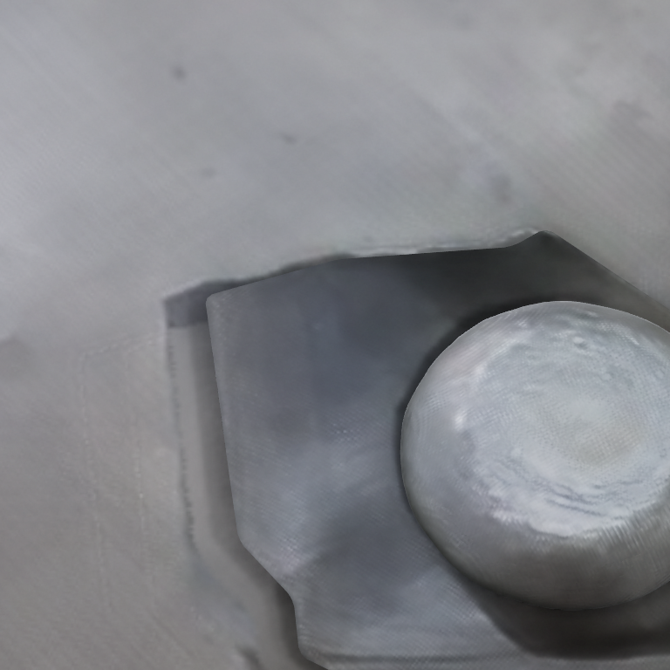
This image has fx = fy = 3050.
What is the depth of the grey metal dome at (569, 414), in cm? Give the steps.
True size ≈ 16.1 cm
Edges: (569, 301), (569, 610)
Apparent size = 610 - 301 = 309 px
Distance = focal length * true size / apparent size = 3050 * 16.1 / 309 = 158.9 cm
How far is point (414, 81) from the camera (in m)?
1.670
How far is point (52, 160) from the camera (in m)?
1.640
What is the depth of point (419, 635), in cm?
147.1
